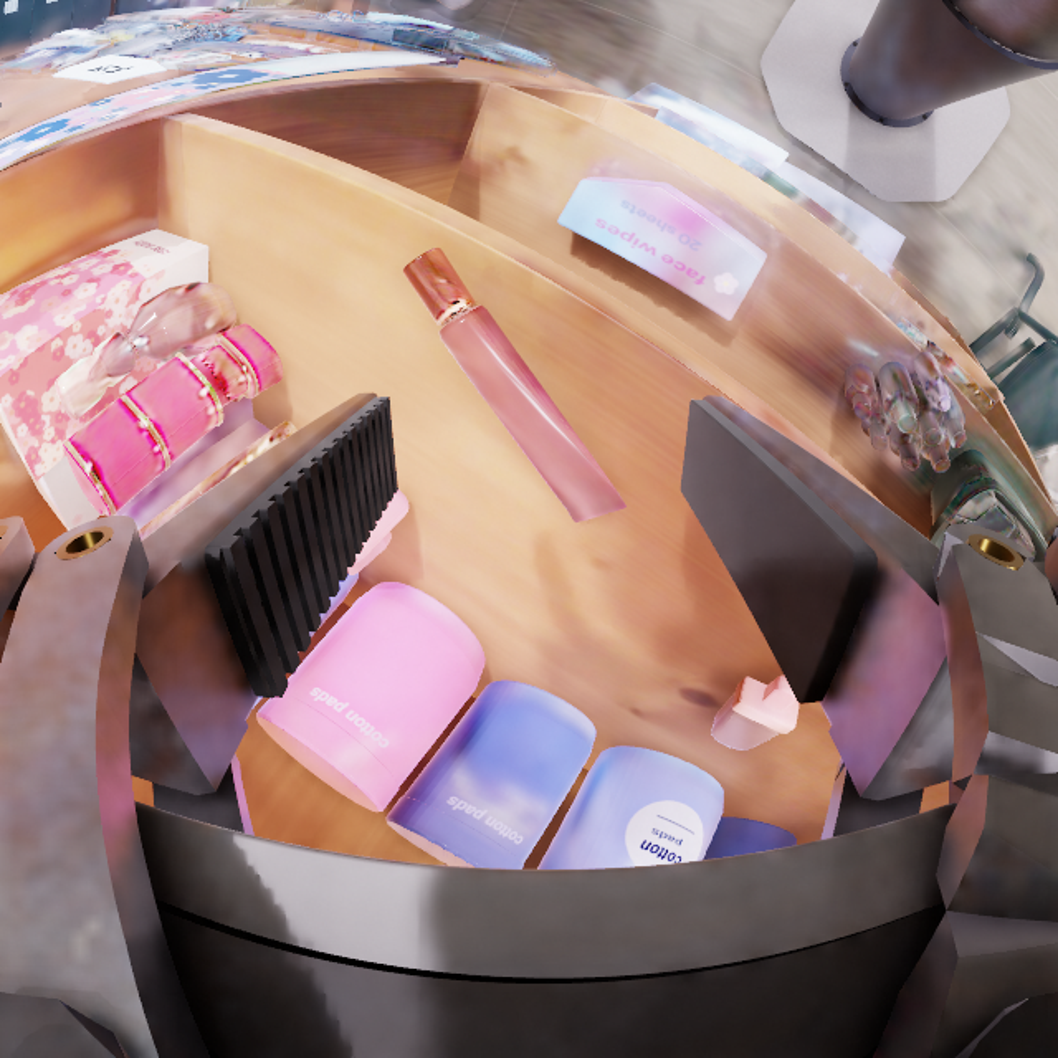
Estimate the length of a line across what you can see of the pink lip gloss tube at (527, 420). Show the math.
Physical size ≈ 2.0 cm
Edges: (510, 432), (553, 402)
Apparent size = √((553 - 510)² + (432 - 402)²) = 52 px
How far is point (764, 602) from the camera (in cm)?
6.4
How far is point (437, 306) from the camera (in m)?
0.161
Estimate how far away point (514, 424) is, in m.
0.184
